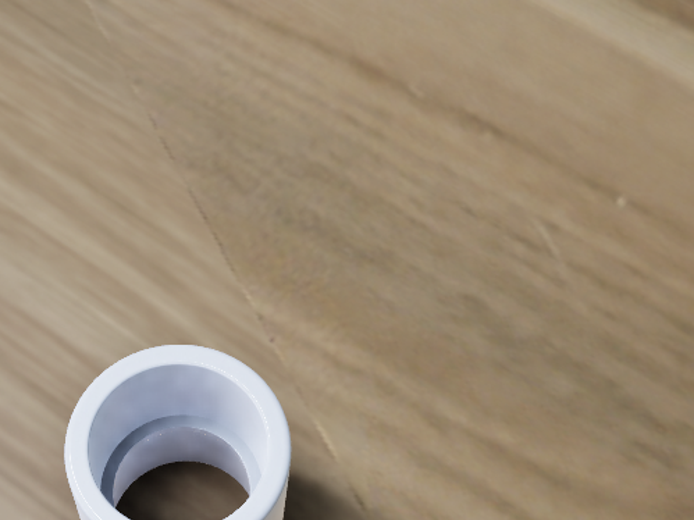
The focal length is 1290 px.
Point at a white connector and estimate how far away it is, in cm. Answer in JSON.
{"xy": [192, 402], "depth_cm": 20.7}
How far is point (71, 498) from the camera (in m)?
0.229
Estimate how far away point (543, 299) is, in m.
0.246
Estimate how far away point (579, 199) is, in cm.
25.6
